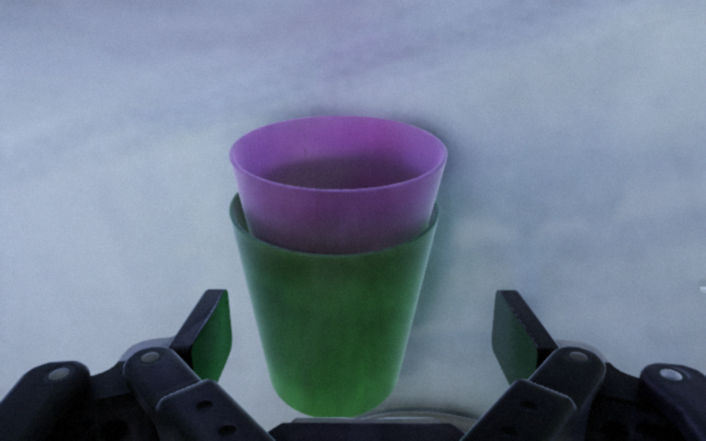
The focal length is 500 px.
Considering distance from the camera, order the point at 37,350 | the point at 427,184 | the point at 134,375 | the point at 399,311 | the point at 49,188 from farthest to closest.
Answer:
the point at 37,350 → the point at 49,188 → the point at 399,311 → the point at 427,184 → the point at 134,375

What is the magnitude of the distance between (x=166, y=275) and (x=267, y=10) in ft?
0.600

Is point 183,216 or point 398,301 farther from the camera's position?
point 183,216

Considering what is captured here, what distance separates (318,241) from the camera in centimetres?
15.8

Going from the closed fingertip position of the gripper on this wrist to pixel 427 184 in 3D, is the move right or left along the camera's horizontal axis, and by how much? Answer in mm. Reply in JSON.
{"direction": "right", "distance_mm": 21}

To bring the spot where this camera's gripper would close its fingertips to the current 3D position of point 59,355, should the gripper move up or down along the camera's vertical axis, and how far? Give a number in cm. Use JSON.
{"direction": "down", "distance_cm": 6.4}

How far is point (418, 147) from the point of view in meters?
0.199

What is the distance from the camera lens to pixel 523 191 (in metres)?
0.201

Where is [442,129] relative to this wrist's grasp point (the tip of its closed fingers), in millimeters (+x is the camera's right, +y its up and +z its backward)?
(34, 65, -28)

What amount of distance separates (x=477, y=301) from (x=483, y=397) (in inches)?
1.95

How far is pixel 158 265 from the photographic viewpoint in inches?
11.19

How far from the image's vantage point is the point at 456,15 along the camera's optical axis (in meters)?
0.179

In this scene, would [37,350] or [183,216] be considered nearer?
[183,216]

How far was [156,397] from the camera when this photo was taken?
0.339 ft

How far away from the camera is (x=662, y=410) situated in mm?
106

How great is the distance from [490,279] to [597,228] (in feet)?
0.155

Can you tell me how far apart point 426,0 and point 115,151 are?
0.183 m

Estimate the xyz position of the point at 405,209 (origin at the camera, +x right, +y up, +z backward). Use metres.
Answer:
(0.017, 0.004, -0.158)

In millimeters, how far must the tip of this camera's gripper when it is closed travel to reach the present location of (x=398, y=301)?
13

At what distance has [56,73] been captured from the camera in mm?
167

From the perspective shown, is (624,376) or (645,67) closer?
(624,376)

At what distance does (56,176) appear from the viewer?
0.952 ft

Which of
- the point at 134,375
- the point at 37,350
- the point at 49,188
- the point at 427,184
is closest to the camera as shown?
the point at 134,375

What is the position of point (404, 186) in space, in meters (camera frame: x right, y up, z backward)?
(0.016, 0.010, -0.152)

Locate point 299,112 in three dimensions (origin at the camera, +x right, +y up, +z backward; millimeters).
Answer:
(-24, 48, -224)

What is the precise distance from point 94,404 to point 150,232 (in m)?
0.180

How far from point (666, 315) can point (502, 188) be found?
8.0 cm
